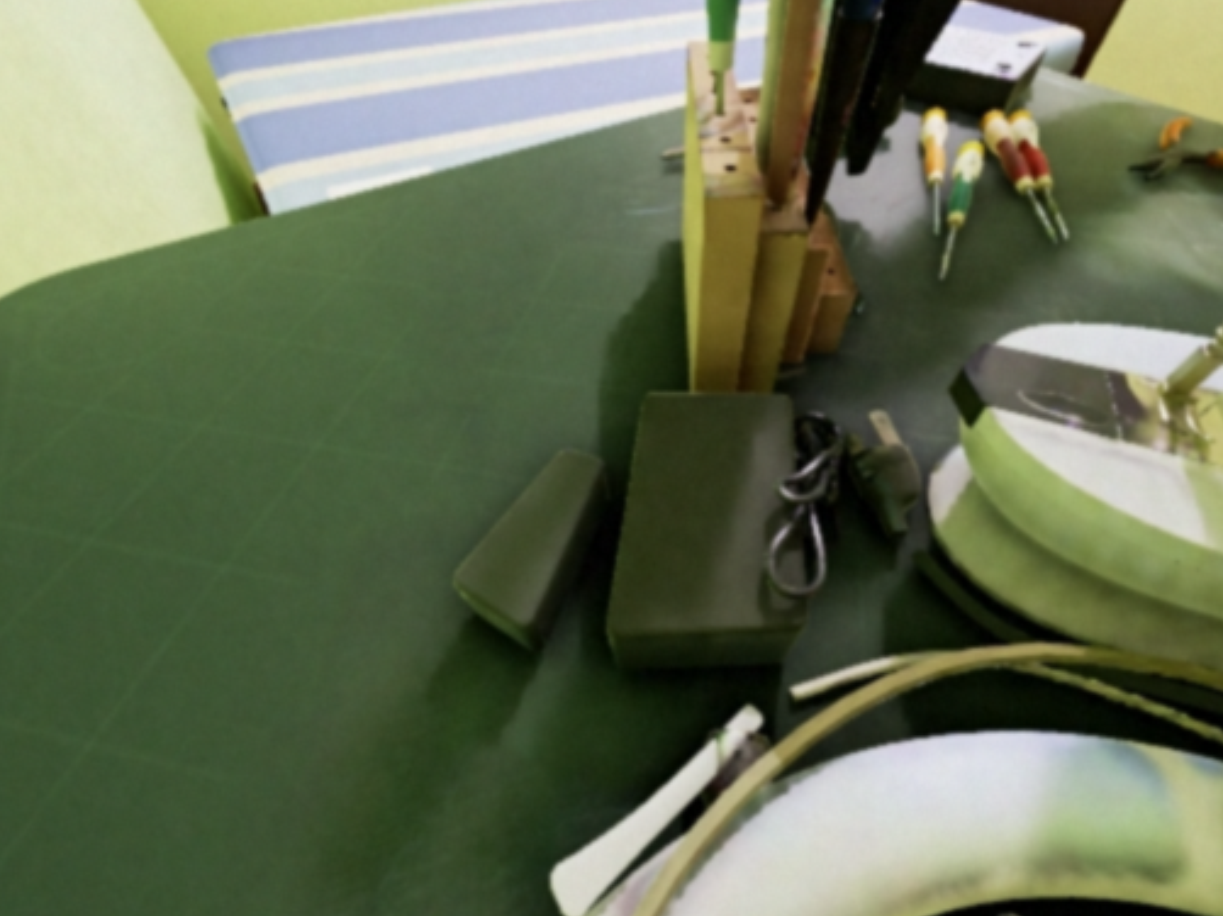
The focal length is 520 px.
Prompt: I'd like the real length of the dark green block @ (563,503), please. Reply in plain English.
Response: It comes to about 5.5 cm.

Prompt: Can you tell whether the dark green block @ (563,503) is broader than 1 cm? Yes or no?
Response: Yes

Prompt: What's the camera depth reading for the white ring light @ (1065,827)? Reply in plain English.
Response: The depth is 9.8 cm.

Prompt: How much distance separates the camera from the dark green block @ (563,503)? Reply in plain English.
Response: Close to 15.1 cm.

